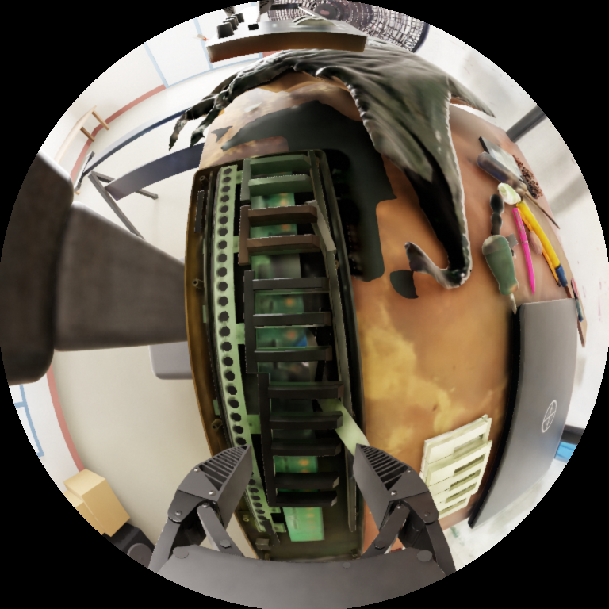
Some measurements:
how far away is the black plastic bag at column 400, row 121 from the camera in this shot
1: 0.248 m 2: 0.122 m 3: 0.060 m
2
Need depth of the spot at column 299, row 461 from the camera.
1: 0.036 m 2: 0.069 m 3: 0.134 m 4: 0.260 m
3
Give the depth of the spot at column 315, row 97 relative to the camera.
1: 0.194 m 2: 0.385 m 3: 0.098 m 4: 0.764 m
1
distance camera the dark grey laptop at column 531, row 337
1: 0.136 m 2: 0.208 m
1
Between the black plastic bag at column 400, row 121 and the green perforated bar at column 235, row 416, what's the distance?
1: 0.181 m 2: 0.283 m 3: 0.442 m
2
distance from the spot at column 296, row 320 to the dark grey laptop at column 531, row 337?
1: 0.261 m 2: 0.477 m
1
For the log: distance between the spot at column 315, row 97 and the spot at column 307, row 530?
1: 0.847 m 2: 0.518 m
2
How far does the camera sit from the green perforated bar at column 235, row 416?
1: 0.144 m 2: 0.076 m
1
